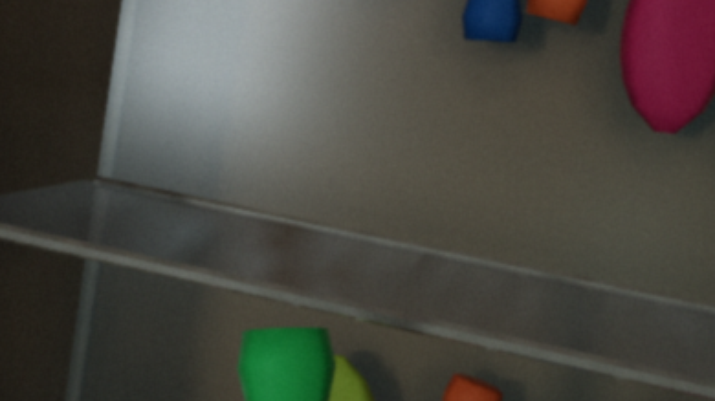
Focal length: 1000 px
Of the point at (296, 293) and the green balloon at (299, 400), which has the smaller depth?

The green balloon at (299, 400).

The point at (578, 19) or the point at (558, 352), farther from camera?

The point at (578, 19).

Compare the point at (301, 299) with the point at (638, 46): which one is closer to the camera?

The point at (301, 299).

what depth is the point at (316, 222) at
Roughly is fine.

16 centimetres.

